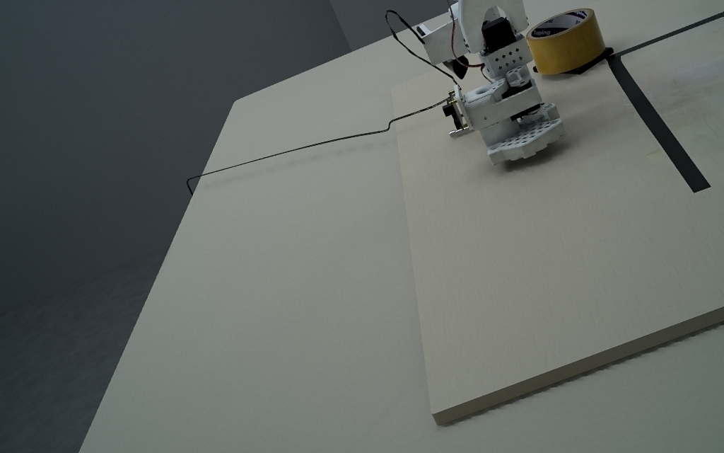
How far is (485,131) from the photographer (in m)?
1.19

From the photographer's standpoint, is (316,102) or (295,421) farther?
(316,102)

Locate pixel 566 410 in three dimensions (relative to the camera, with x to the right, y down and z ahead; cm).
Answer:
(14.8, 13.4, 78.5)

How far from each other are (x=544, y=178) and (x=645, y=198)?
15.3 cm

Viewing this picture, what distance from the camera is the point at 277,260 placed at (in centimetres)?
126.8

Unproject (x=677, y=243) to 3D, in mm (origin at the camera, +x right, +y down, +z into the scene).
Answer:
(263, 14, 903)

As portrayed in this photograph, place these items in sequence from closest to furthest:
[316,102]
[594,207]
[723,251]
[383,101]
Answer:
[723,251] → [594,207] → [383,101] → [316,102]

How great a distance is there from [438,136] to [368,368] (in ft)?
1.60

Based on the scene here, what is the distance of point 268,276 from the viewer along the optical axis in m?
1.24

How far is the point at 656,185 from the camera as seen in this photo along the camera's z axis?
101.1cm

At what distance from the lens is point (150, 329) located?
1245 mm

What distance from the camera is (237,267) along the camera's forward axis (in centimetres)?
130.0

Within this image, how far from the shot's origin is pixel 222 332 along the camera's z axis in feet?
3.79

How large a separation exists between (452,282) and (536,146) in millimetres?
232

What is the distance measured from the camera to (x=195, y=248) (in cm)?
142.5

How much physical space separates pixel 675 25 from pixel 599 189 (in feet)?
1.38

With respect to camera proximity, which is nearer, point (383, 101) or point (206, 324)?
point (206, 324)
